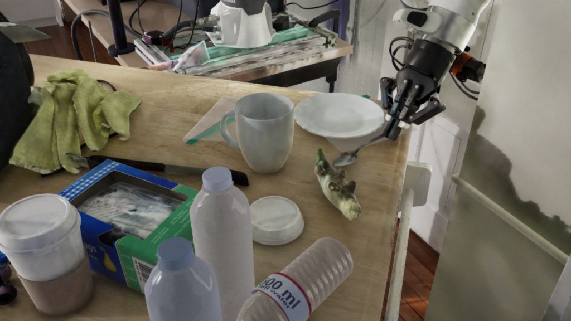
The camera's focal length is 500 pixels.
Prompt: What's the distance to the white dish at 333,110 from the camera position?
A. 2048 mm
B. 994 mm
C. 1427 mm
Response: B. 994 mm

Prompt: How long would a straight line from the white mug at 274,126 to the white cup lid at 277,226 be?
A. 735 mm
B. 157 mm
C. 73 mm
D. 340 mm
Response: B. 157 mm

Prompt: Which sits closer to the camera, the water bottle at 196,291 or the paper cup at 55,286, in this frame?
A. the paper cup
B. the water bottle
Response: B. the water bottle

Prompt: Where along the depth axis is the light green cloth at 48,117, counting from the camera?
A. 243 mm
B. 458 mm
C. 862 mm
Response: C. 862 mm

